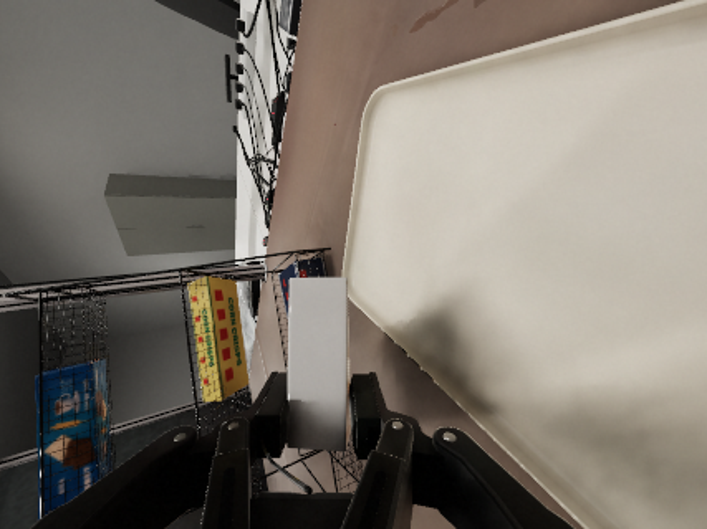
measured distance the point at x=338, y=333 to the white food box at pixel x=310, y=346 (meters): 0.018
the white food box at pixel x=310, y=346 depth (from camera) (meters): 0.144
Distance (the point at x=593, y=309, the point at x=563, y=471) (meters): 0.114
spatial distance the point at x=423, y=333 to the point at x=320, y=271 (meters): 0.216
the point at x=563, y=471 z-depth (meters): 0.183
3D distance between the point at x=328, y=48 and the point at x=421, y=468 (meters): 0.509
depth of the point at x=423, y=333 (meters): 0.277
